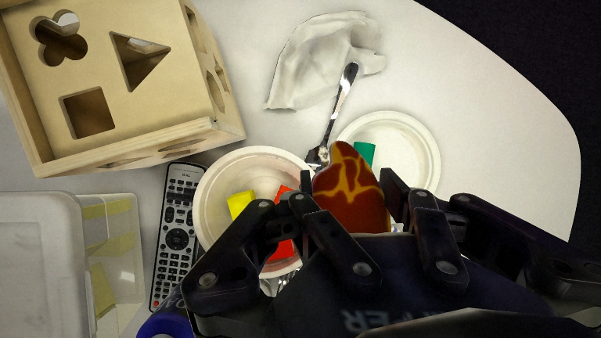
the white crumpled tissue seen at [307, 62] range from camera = 11.8 inches
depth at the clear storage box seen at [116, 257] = 10.7 inches
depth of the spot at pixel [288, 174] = 12.6 inches
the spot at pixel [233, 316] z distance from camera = 2.9 inches
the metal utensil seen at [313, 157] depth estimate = 12.8 inches
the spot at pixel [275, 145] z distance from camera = 12.8 inches
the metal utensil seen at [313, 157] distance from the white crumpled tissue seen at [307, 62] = 4.8 inches
